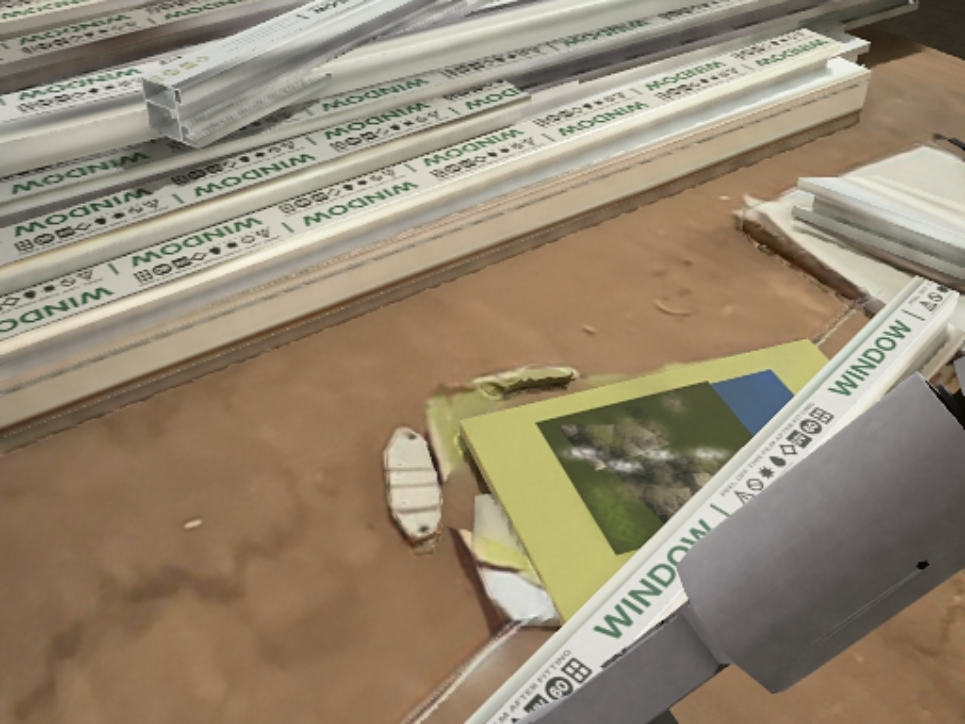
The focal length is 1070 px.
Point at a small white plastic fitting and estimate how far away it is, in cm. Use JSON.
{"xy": [421, 523], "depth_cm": 70.1}
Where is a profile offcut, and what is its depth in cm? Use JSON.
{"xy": [890, 227], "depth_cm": 95.8}
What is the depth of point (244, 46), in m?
0.909
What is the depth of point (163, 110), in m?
0.892
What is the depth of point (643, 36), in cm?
110.8
